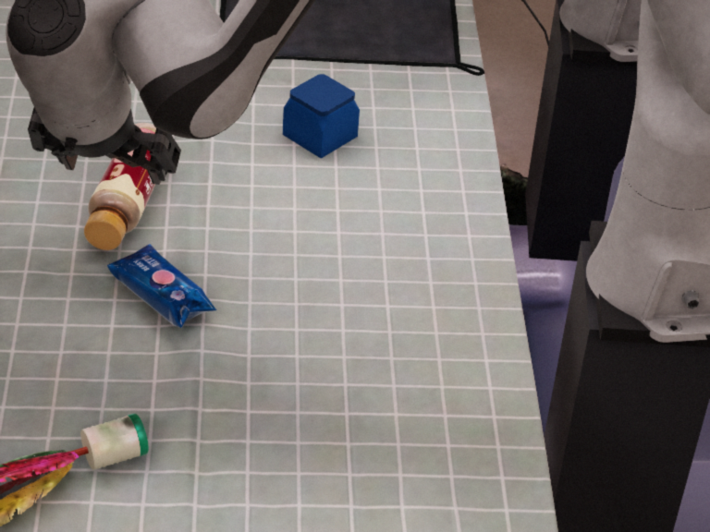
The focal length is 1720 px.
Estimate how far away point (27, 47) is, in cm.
144.7
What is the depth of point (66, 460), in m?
1.53
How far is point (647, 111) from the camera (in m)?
1.63
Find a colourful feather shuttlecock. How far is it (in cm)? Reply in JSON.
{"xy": [98, 442], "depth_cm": 154.1}
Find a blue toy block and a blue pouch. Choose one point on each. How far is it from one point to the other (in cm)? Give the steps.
Blue toy block: at (334, 106), depth ≈ 190.8 cm
Blue pouch: at (159, 277), depth ≈ 171.5 cm
Difference in the image plane ≈ 25.6 cm
Depth difference = 190.8 − 171.5 = 19.3 cm
Straight-line distance = √(difference in the image plane² + depth difference²) = √(25.6² + 19.3²) = 32.1 cm
